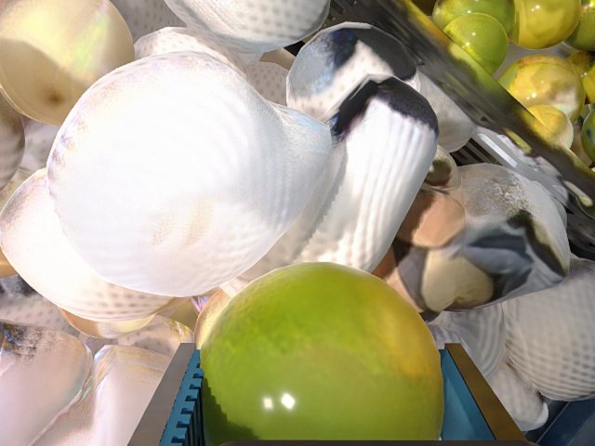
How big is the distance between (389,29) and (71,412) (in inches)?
10.71

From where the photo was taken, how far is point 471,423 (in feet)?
0.32

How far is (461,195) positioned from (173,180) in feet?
0.61

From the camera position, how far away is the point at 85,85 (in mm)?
256

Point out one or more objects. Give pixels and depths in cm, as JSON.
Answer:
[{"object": "white net-wrapped fruit", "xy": [163, 196], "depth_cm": 18.0}]

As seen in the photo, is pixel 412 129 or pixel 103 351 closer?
pixel 412 129

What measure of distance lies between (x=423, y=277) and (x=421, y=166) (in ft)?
0.26

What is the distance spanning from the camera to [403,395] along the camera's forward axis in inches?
4.08

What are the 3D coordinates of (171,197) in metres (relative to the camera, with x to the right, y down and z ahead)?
(-0.042, -0.009, 0.180)

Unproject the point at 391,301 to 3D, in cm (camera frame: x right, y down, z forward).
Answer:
(2.0, 1.7, 11.5)

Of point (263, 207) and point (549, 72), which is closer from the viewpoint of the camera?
point (263, 207)

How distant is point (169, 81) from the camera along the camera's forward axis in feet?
0.60

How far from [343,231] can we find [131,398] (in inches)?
5.85

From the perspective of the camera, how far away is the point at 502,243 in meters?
0.29

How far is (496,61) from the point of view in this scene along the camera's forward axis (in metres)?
0.30

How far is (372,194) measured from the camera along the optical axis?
24.1 cm

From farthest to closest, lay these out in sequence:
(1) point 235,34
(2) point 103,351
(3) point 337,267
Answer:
(2) point 103,351
(1) point 235,34
(3) point 337,267

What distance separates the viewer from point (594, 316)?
356 millimetres
